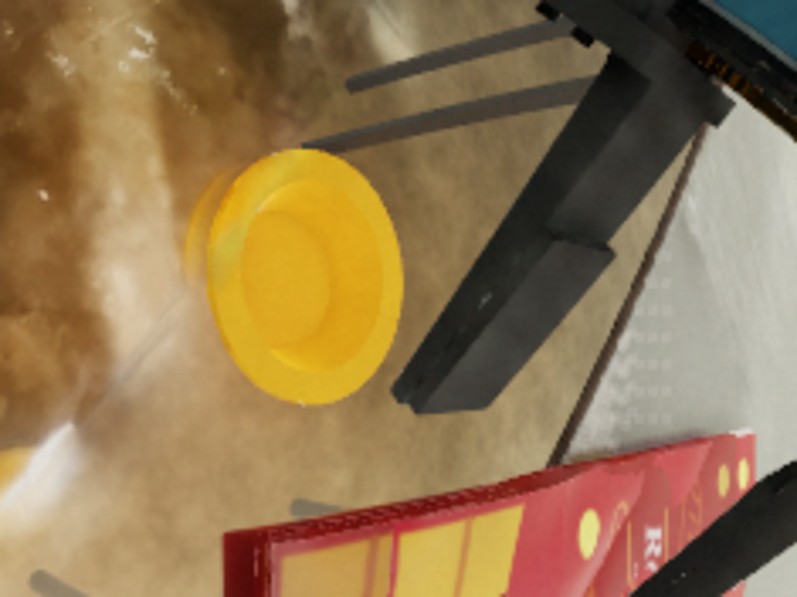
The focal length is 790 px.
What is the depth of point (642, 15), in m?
0.096
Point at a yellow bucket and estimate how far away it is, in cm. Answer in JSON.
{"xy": [289, 279], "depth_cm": 130.0}
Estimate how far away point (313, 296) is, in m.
1.339
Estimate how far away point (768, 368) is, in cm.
33.9
